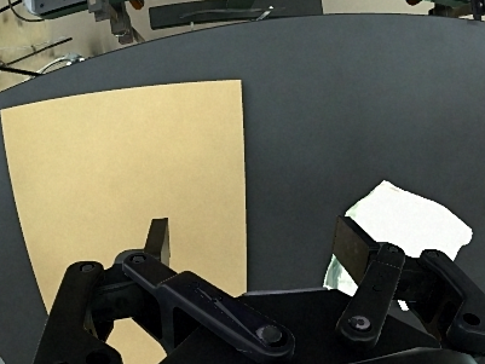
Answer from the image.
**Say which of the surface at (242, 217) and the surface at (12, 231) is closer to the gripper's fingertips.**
The surface at (242, 217) is the closer one.

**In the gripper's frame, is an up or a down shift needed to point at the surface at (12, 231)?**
For pointing at the surface at (12, 231), the required vertical shift in the tool frame is down.

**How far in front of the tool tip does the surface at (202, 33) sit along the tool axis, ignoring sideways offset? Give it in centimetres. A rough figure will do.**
21 cm along the approach axis.

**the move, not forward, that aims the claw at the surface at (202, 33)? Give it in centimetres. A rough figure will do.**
Move 2 cm left and 13 cm up to align with the surface at (202, 33).

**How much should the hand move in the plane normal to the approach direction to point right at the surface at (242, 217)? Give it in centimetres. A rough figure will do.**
The alignment correction needed for the surface at (242, 217) in the gripper's frame is 3 cm right and 8 cm down.

